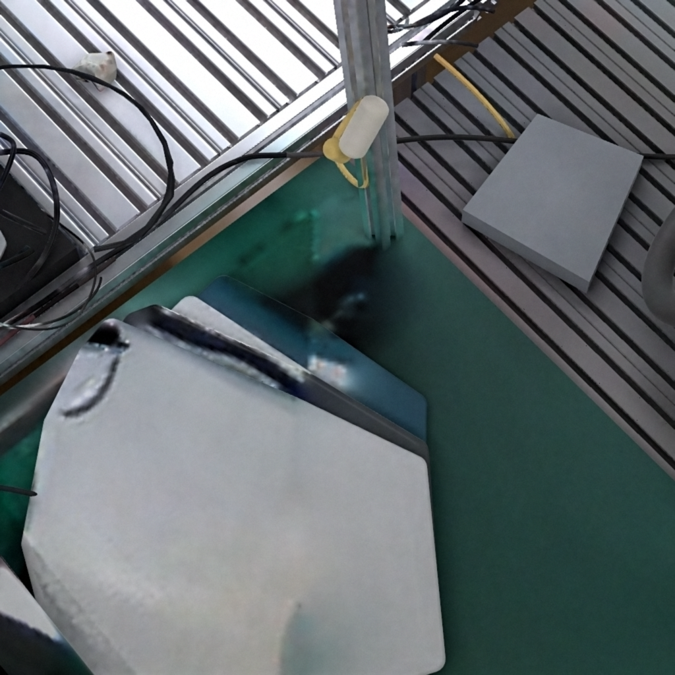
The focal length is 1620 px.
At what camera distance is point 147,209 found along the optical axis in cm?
163.1

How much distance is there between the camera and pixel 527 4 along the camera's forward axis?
2.63 metres

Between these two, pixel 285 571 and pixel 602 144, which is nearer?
pixel 285 571

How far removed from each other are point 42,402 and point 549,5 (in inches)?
27.74

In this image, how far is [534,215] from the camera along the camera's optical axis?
5.383ft

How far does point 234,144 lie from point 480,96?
261mm

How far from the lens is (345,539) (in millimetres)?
1500

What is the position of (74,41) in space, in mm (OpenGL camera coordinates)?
(-280, 314, -1720)

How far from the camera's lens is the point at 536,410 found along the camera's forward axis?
157.3 cm

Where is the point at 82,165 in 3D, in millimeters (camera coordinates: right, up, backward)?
(-261, 176, -1655)

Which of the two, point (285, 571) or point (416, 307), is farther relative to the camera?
point (416, 307)

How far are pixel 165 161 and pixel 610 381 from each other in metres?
0.50

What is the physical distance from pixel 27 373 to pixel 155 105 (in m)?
0.79

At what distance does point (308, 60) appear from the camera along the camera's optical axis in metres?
1.72

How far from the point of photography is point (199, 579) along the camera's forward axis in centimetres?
148.7

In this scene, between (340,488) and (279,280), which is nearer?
(340,488)

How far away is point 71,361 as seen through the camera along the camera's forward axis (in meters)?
1.60
